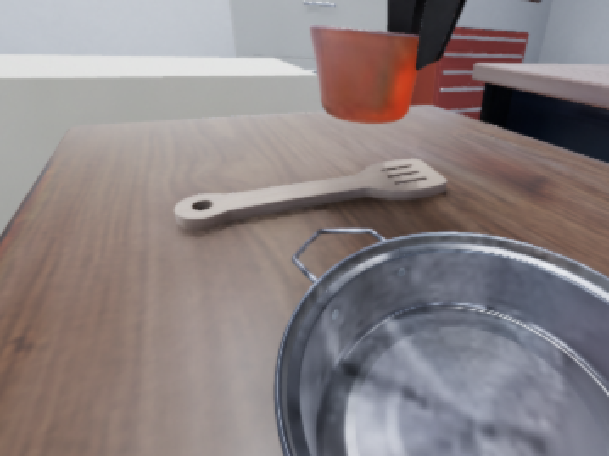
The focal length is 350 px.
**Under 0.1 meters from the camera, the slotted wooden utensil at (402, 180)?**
No.

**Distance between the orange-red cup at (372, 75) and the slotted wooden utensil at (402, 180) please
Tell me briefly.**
Somewhere around 0.075 meters.

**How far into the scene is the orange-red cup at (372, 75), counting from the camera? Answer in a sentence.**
That's 0.157 meters.

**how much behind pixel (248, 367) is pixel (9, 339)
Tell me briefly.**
0.022 meters farther.

